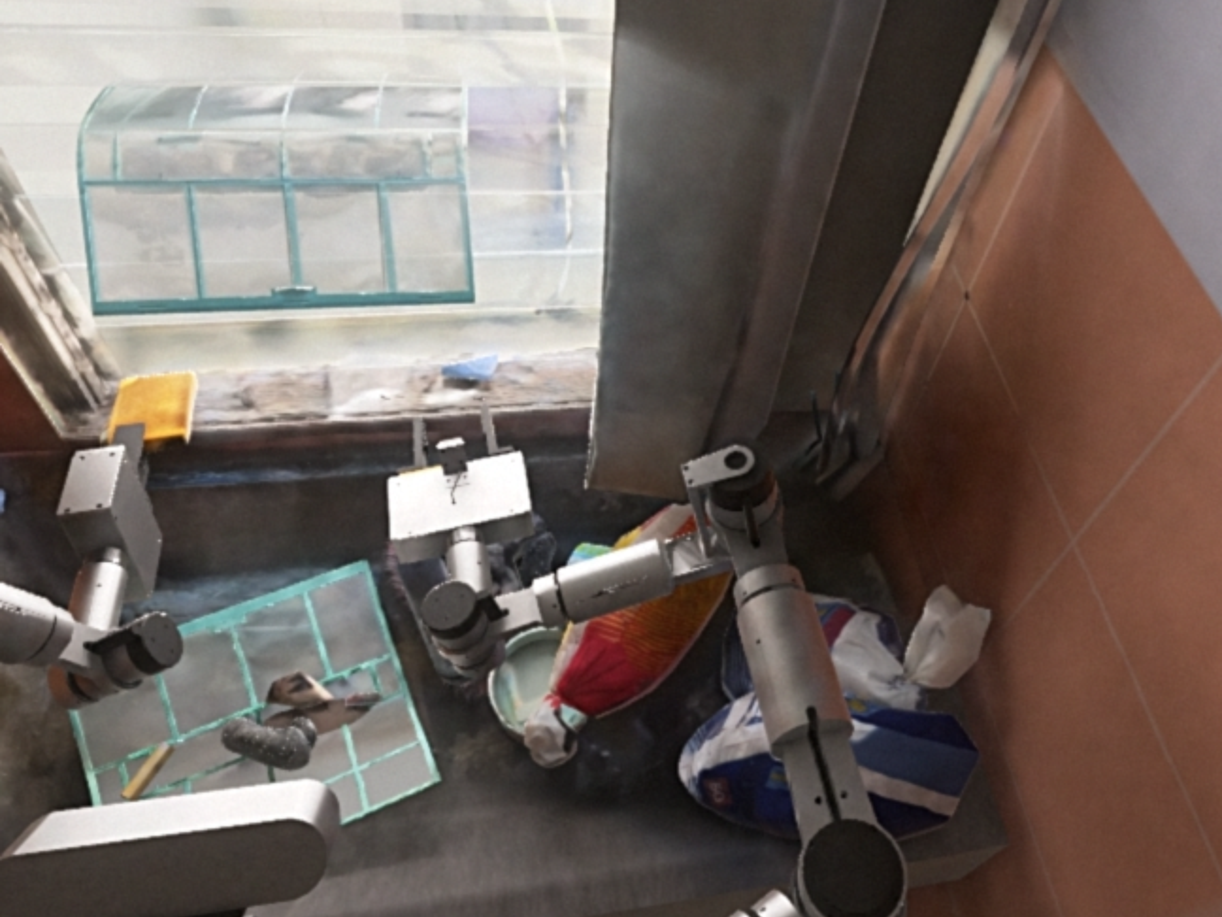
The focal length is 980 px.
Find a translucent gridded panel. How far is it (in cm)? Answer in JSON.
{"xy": [325, 191], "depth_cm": 90.0}
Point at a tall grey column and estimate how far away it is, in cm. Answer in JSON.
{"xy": [726, 140], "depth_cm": 79.0}
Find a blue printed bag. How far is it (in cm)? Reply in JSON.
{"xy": [892, 678], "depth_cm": 105.3}
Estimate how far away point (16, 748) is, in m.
1.031
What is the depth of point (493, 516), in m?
1.020
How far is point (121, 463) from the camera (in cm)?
96.6
